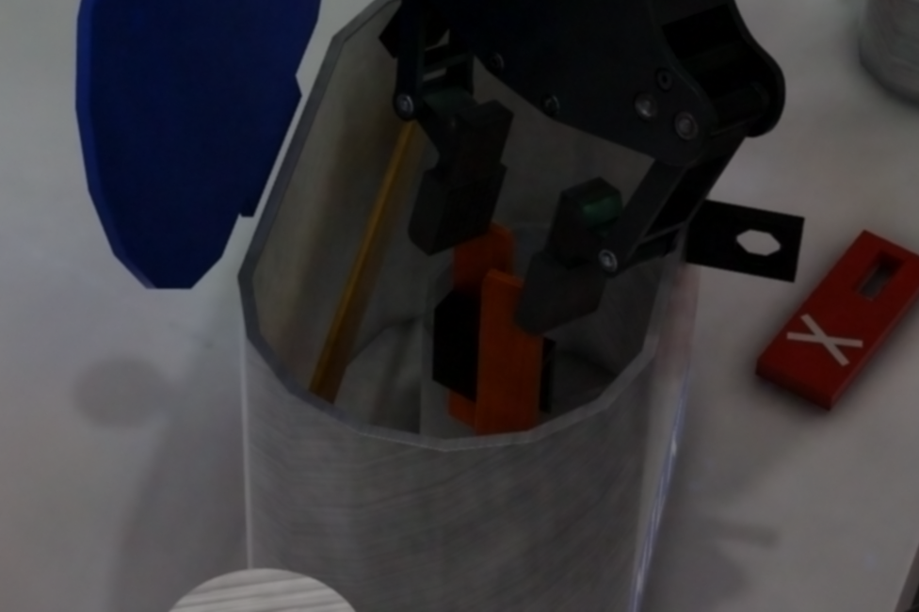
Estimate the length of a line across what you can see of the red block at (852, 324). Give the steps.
Real span: about 2.3 cm
Opposite edges: (811, 291), (880, 346)
Span in the image = sqrt((880 - 811)^2 + (346 - 291)^2) = 88 px
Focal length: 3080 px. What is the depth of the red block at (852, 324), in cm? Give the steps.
Distance = focal length * real span / span in the image = 3080 * 2.3 / 88 = 80.5 cm
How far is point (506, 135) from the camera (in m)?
0.656
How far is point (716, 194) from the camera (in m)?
0.836
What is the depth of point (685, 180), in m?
0.624
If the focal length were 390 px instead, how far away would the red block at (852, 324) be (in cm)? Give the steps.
Distance = focal length * real span / span in the image = 390 * 2.3 / 88 = 10.2 cm
